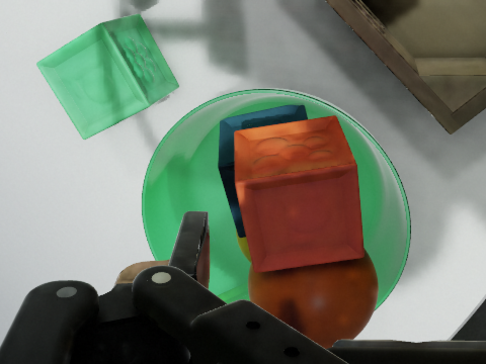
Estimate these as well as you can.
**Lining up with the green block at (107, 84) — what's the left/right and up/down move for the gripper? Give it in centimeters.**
left: 11.5 and up: 1.5

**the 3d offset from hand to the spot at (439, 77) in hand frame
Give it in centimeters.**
right: 6.7, up: 2.7 and forward: 12.0

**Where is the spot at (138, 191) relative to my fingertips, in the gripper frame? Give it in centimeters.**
left: 11.4, down: 7.6 and forward: 22.3

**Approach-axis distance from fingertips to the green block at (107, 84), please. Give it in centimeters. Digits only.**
16.6

